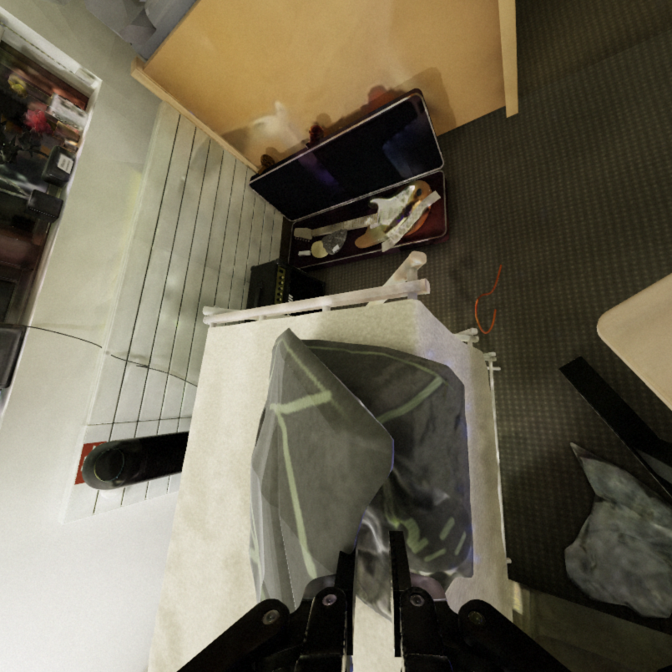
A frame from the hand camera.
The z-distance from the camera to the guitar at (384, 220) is 143 centimeters.
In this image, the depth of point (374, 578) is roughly 22 centimeters.
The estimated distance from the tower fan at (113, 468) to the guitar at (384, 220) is 148 centimeters.
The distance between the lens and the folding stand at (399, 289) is 26 centimeters.
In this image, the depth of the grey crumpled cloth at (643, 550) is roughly 70 centimeters.
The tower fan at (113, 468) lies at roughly 92 centimeters from the camera.
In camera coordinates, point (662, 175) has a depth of 79 centimeters.
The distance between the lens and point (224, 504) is 35 centimeters.
